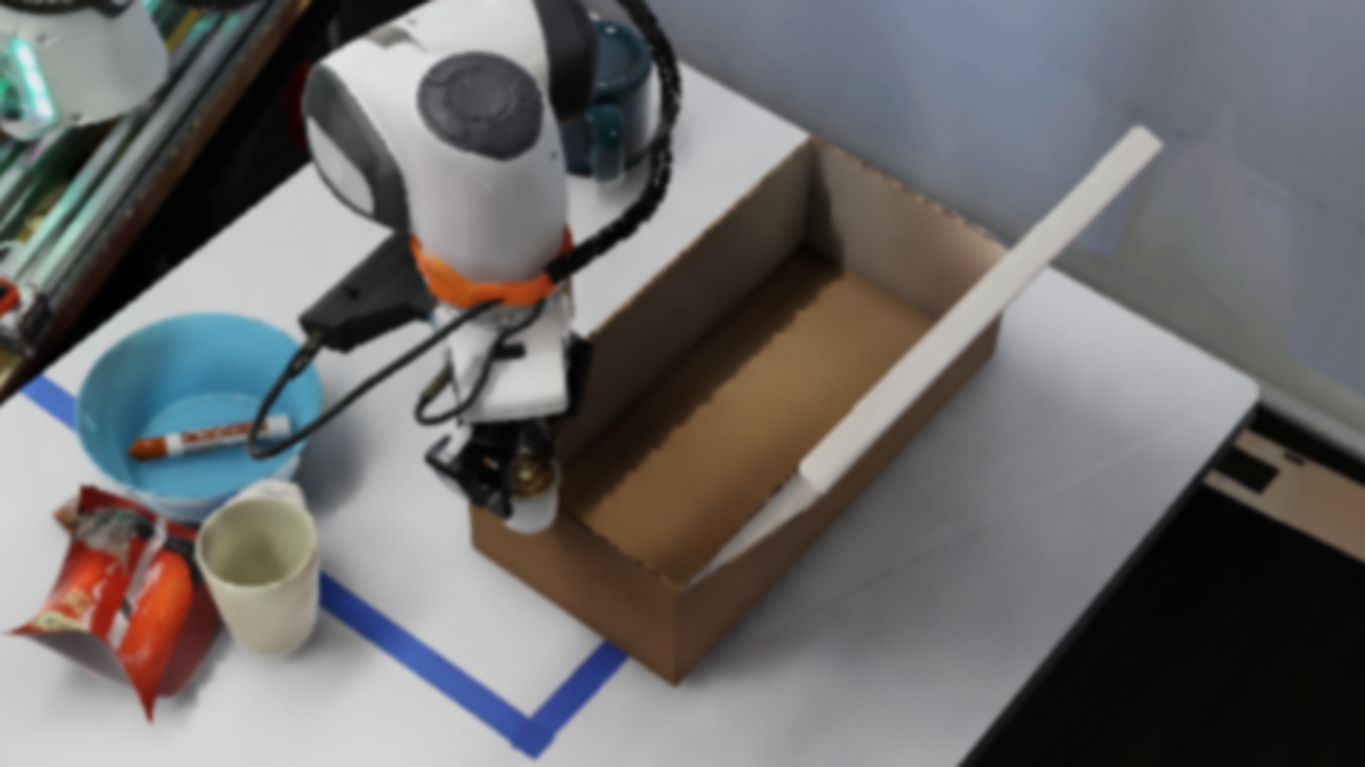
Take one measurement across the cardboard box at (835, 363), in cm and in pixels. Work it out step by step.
Physical size ~ 22.4 cm
Edge pixels: (701, 235), (913, 437)
Apparent size = sqrt((913 - 701)**2 + (437 - 235)**2) = 293 px
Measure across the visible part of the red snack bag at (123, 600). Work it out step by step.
Physical size ~ 11.9 cm
Edge pixels: (60, 566), (211, 649)
Apparent size = sqrt((211 - 60)**2 + (649 - 566)**2) = 172 px
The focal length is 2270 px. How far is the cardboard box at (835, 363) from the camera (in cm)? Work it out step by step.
Depth = focal length * physical size / apparent size = 2270 * 22.4 / 293 = 173.5 cm
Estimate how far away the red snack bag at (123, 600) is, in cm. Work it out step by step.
Depth = focal length * physical size / apparent size = 2270 * 11.9 / 172 = 157.1 cm
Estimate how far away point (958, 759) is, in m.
1.60
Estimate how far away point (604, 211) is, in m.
1.90
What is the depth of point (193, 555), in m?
1.60
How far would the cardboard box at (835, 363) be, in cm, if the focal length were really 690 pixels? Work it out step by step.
Depth = focal length * physical size / apparent size = 690 * 22.4 / 293 = 52.8 cm
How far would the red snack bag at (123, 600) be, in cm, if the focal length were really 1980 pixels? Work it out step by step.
Depth = focal length * physical size / apparent size = 1980 * 11.9 / 172 = 137.0 cm
